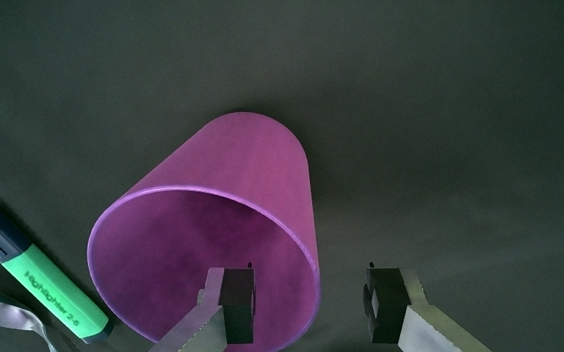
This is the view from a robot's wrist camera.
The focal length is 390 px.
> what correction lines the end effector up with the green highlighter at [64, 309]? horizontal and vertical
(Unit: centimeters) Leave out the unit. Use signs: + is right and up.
-15.0, -10.6
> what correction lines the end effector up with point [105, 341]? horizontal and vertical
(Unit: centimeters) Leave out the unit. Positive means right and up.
-14.0, -15.6
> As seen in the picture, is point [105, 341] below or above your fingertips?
below
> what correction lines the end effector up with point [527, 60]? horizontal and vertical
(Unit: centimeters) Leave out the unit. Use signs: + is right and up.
9.0, 5.7
